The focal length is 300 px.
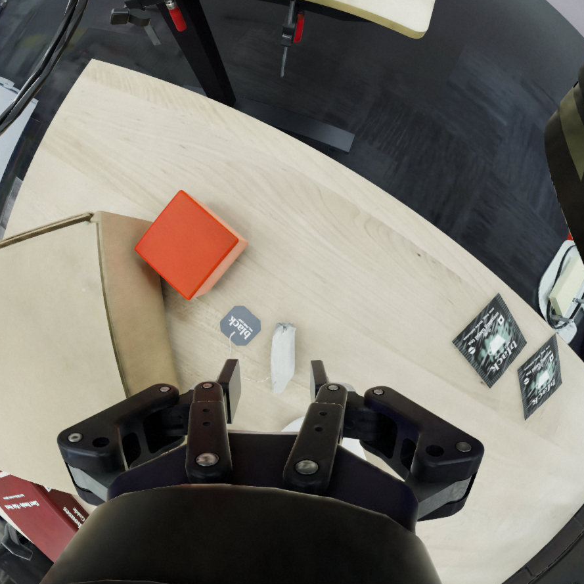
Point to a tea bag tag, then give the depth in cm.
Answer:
(240, 325), 23.7 cm

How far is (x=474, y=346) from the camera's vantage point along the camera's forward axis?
24.0 centimetres

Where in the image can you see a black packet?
(546, 368)

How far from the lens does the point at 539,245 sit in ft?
3.625

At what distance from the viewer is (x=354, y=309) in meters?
0.238

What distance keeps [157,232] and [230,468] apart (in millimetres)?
153

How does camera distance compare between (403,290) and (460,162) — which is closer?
(403,290)

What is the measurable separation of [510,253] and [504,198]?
24.8 cm

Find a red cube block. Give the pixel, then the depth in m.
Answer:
(185, 223), 0.176 m

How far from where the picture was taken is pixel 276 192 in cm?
22.6

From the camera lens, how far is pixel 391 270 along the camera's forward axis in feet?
0.770

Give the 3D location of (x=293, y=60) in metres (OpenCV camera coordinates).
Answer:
(0.009, -0.948, 0.997)

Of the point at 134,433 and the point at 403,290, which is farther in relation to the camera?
the point at 403,290

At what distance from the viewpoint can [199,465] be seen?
0.213ft

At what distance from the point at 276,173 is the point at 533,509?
59.5cm

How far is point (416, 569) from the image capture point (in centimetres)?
2.7

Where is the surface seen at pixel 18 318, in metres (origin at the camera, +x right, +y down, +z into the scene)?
(-0.190, 0.020, 0.150)

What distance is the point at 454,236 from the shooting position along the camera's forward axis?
1.098 m

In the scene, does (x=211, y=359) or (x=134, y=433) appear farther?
(x=211, y=359)

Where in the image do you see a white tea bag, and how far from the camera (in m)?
(286, 334), 0.209 m

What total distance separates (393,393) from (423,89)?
4.523 ft
